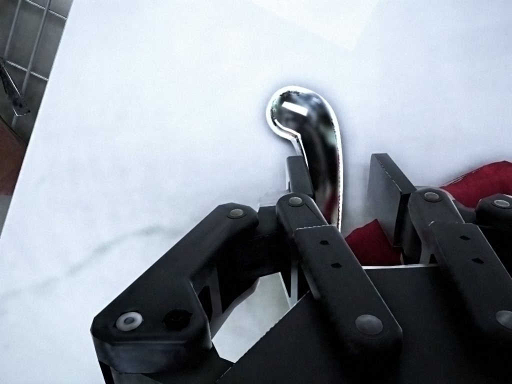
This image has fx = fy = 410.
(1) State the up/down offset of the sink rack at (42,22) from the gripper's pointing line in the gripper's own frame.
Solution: 4.0 cm up
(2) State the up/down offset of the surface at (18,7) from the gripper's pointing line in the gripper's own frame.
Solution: 5.2 cm up
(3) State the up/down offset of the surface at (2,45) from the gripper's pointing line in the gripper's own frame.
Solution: 1.5 cm up
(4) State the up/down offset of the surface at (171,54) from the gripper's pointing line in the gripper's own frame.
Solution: 4.4 cm up
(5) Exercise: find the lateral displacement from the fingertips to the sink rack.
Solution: 22.6 cm to the left
